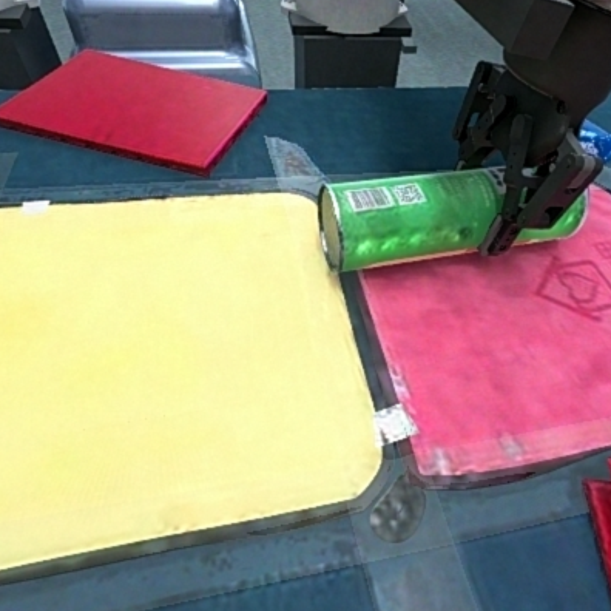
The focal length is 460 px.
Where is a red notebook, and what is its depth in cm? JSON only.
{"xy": [107, 101], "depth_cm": 47.3}
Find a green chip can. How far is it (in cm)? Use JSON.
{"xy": [403, 204], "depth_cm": 33.4}
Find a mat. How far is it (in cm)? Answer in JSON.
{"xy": [173, 357], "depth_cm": 31.4}
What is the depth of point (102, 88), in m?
0.486
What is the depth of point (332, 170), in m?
0.460
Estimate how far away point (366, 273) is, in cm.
37.8
